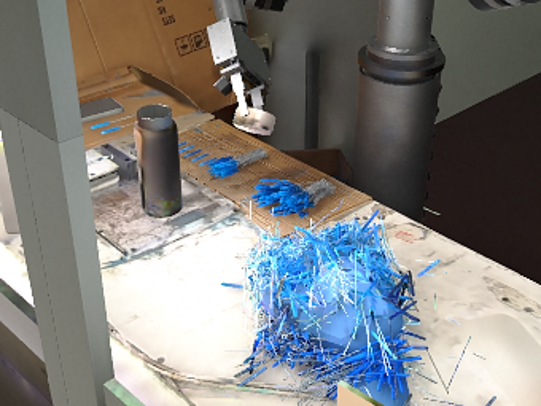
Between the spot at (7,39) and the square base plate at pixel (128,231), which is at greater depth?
square base plate at pixel (128,231)
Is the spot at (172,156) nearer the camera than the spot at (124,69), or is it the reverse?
spot at (172,156)
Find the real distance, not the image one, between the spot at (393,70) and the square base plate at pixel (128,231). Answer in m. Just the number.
0.57
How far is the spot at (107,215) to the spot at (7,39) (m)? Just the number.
0.90
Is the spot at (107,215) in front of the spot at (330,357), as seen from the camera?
no
